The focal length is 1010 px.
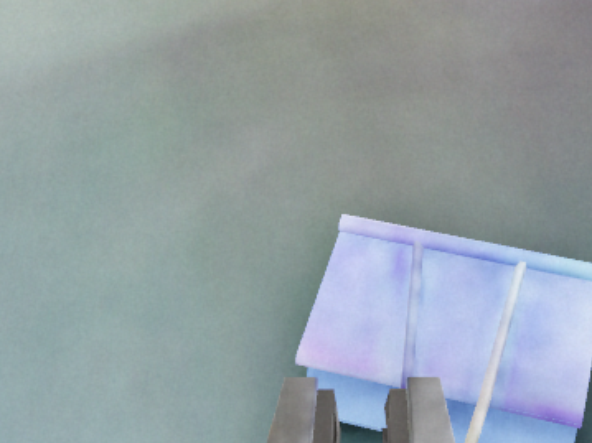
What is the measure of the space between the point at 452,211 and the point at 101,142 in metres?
0.07

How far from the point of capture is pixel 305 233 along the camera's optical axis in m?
0.19

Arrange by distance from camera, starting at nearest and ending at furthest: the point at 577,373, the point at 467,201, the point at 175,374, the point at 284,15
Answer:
the point at 577,373 → the point at 175,374 → the point at 467,201 → the point at 284,15

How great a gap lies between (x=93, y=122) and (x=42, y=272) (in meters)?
0.04

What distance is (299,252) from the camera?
19.0 centimetres

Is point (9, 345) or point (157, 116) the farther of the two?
point (157, 116)

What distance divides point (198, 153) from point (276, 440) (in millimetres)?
109

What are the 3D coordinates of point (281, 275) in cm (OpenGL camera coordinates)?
(-0.3, -1.0, -18.7)

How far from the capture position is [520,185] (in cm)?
19.9

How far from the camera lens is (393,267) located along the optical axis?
6.18 inches

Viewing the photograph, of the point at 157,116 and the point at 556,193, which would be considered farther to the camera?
the point at 157,116

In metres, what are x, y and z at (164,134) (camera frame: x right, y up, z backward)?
(-0.027, 0.018, -0.213)

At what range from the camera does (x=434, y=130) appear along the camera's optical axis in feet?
0.69

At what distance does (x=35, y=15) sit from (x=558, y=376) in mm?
157

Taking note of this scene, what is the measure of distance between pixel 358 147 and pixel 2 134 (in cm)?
7.4

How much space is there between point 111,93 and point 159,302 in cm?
5.9

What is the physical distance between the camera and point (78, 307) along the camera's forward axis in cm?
18.4

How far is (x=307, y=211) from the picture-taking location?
0.20 m

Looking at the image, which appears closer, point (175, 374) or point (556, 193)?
point (175, 374)

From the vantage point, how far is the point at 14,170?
20.8 centimetres

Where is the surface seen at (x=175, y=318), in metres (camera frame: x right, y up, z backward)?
(-0.021, -0.017, -0.182)

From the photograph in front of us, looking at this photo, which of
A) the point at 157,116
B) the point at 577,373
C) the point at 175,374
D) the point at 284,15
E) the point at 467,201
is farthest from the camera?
the point at 284,15

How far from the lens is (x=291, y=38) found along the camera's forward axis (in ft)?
0.76
